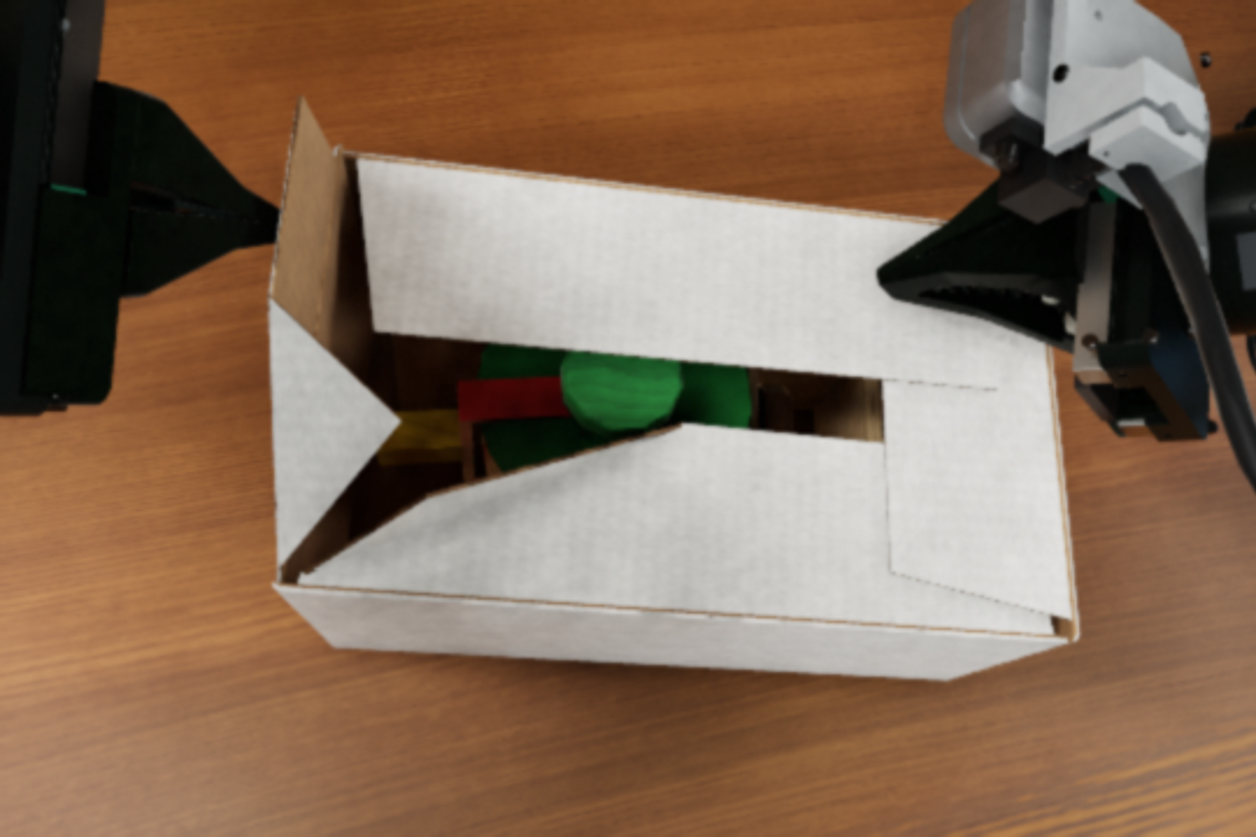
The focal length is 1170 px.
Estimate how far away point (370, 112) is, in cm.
51.3
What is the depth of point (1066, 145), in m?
0.265
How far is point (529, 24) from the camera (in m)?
0.543
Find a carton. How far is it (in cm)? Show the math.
Pixel: (701, 275)
Edge pixels: (269, 369), (1057, 411)
Apparent span = sqrt((1057 - 269)^2 + (411 - 369)^2) = 789 px
Physical span ≈ 24.7 cm
Depth = focal length * physical span / apparent span = 1170 * 24.7 / 789 = 36.6 cm
